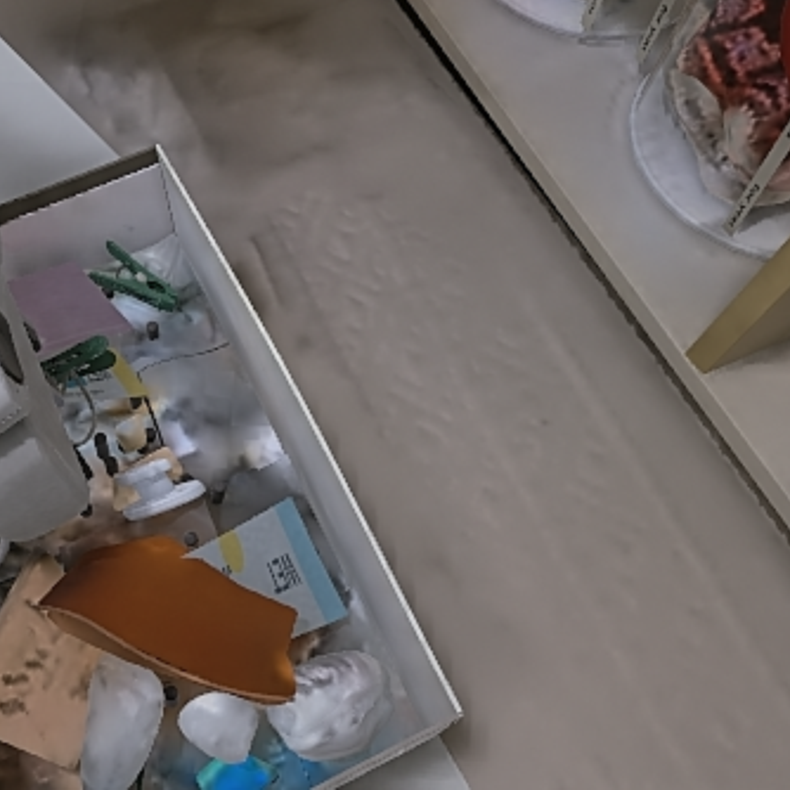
Give your best guess for how wide the white crumpled ball is.
[a] 45 mm
[b] 30 mm
[c] 67 mm
[d] 101 mm
-> [a] 45 mm
Grasp planning: width of the orange brown curved sheet?
[a] 57 mm
[b] 157 mm
[c] 95 mm
-> [a] 57 mm
How long is the orange brown curved sheet at its longest point?
[a] 109 mm
[b] 62 mm
-> [a] 109 mm
